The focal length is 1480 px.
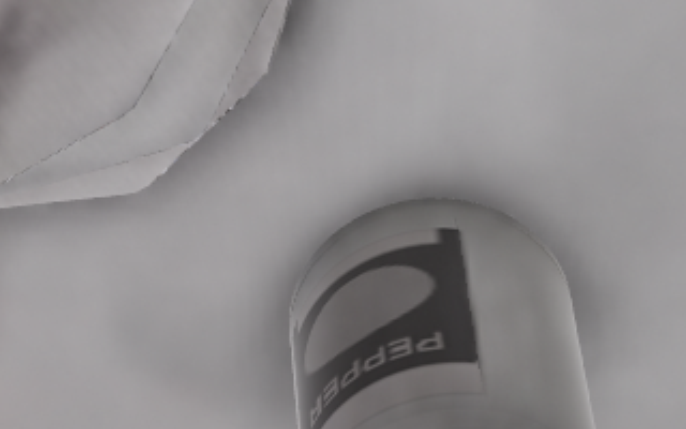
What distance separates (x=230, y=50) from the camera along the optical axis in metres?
0.20

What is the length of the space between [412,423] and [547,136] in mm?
58

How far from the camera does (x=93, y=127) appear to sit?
20.7cm

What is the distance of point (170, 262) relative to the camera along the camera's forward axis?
0.23 meters

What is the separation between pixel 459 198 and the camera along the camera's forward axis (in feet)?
0.74

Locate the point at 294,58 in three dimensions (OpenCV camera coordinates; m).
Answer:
(-0.007, -0.022, 0.214)

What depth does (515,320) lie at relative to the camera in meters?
0.20

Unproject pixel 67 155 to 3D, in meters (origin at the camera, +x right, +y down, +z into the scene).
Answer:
(-0.040, -0.008, 0.211)

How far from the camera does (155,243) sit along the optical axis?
0.23m

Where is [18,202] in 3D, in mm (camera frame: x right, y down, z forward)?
(-48, -2, 215)

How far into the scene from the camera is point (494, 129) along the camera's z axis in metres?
0.22

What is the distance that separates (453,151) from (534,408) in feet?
0.16

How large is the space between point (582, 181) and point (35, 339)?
9.0 centimetres

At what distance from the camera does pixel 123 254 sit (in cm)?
22.9

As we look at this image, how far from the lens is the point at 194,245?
0.23m
